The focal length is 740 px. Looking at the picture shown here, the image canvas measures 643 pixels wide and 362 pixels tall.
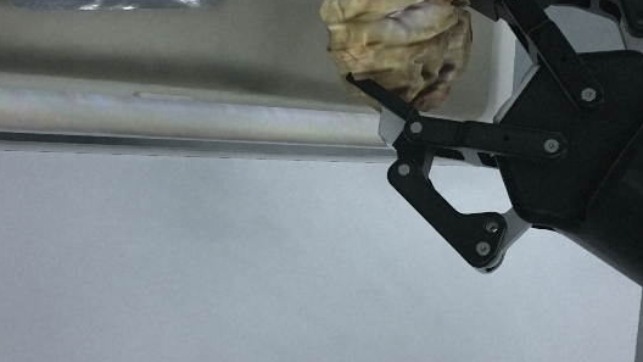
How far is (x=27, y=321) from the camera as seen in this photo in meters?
0.374

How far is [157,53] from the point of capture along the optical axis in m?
0.707

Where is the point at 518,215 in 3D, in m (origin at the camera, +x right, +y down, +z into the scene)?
(0.081, 0.014, 0.304)

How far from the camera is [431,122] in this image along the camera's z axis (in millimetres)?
317

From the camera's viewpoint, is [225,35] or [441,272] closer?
[441,272]

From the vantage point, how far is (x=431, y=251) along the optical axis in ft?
1.619

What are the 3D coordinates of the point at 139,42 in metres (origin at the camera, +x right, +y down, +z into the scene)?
(-0.170, -0.130, 0.700)

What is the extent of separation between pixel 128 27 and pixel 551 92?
1.600 feet

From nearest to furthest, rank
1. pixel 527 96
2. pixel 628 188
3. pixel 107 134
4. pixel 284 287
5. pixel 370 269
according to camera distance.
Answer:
pixel 628 188
pixel 527 96
pixel 107 134
pixel 284 287
pixel 370 269

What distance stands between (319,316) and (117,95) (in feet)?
0.581

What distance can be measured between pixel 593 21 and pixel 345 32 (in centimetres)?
143.5

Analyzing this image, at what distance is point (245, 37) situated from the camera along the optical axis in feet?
2.401

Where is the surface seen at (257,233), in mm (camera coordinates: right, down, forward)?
(-37, 30, 431)

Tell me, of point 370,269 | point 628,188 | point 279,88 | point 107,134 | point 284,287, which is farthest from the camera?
point 279,88

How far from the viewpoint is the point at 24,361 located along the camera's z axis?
375 mm

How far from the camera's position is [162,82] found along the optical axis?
0.684 m

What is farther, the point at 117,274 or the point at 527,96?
the point at 117,274

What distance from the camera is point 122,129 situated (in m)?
0.389

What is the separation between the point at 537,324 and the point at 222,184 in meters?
0.273

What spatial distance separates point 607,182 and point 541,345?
1.023ft

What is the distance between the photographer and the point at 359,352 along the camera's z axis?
1.551ft

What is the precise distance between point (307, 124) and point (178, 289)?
11.9cm

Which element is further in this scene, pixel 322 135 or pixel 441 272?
pixel 441 272
